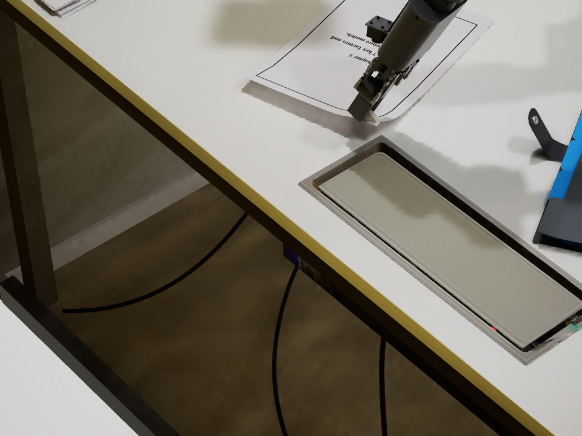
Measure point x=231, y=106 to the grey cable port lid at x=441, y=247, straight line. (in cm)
37
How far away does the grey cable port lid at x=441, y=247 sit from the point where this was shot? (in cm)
239
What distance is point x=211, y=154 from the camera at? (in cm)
252
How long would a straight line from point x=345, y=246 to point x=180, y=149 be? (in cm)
32
